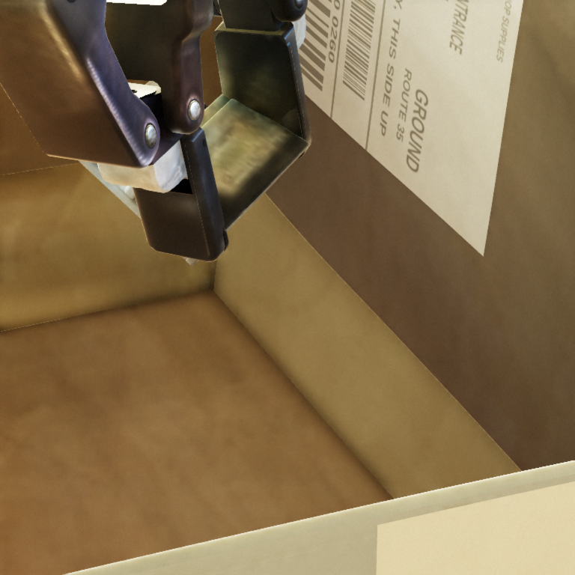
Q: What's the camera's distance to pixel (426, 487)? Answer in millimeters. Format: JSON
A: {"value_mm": 687}
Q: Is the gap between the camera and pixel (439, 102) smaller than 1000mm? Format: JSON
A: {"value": true}
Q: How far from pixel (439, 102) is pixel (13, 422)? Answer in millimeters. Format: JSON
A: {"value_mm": 224}
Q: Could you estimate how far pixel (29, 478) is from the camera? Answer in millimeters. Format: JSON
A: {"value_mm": 704}
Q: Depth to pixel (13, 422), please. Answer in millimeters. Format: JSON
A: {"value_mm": 733}
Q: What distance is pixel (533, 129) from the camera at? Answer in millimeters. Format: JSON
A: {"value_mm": 573}
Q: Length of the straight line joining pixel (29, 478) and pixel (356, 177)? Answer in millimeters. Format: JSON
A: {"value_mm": 166}
